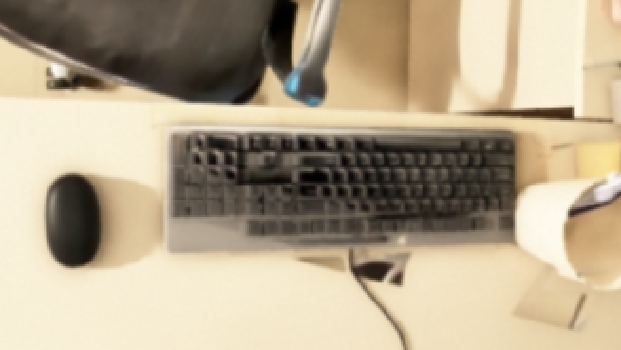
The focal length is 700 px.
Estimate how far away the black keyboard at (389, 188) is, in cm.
87.9
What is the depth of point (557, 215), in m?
0.801
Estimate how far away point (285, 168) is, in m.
0.831
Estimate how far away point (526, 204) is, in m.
0.887
